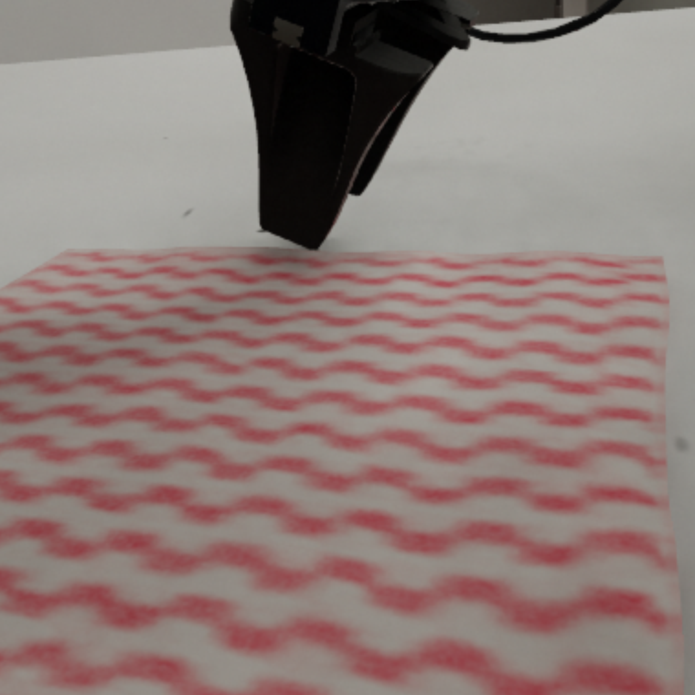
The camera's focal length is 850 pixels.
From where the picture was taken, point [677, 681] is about 13 cm away.
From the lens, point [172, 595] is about 16 cm away.
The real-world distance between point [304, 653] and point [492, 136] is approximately 34 cm.
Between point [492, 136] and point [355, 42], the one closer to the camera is point [355, 42].
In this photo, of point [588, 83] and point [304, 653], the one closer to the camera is point [304, 653].
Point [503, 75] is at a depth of 55 cm.
